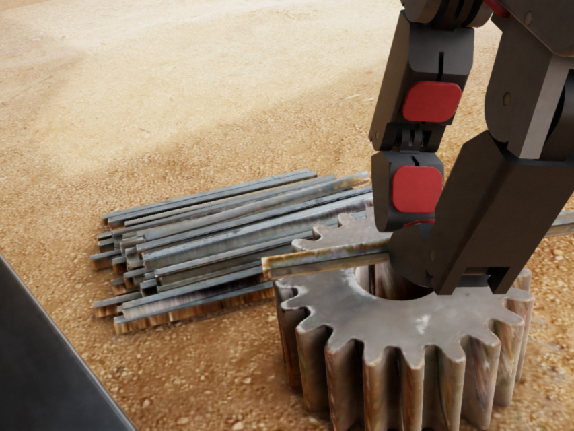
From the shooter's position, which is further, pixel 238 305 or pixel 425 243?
pixel 238 305

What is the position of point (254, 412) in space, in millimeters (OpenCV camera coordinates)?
(-24, 143, 409)

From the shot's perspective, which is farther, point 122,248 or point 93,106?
point 93,106

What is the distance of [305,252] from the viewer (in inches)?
14.48

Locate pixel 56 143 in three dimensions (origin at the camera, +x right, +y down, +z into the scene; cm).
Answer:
(-36.5, -11.5, 90.0)

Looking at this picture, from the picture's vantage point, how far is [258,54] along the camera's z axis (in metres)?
1.167

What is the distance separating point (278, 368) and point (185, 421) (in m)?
0.081

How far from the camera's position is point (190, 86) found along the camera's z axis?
3.448ft

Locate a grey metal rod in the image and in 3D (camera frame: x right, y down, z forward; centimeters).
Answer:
(287,266), at (0.0, 3.3, 36.1)

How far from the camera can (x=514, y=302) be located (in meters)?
0.366

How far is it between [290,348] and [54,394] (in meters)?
0.317

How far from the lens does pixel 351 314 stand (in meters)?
0.369

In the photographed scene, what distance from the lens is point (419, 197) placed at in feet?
1.180

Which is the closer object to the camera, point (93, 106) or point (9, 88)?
point (93, 106)

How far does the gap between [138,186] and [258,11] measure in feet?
2.712

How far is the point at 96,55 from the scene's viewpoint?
129.6 cm

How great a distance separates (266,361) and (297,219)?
160 mm

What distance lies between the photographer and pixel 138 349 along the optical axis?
0.477m
